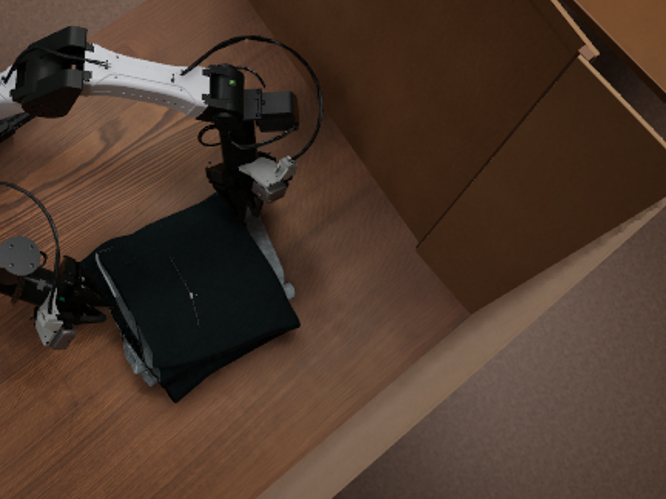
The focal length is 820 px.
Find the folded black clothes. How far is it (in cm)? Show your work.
Pixel: (202, 322)
Opposite edges: (150, 223), (235, 360)
Size in the image = sqrt((235 - 150)^2 + (360 - 223)^2) = 161 px
Physical size: about 26.7 cm
Distance from the camera = focal length * physical size / size in the image = 820 * 26.7 / 161 = 136.0 cm
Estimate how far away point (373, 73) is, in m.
1.21
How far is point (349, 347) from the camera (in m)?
1.39
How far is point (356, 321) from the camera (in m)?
1.40
